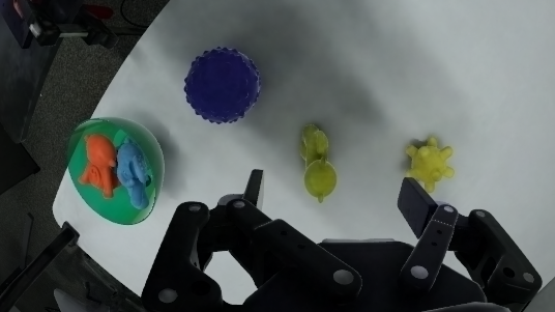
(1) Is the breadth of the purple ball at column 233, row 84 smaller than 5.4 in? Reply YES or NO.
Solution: YES
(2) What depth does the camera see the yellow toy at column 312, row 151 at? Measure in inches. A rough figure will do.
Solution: 13
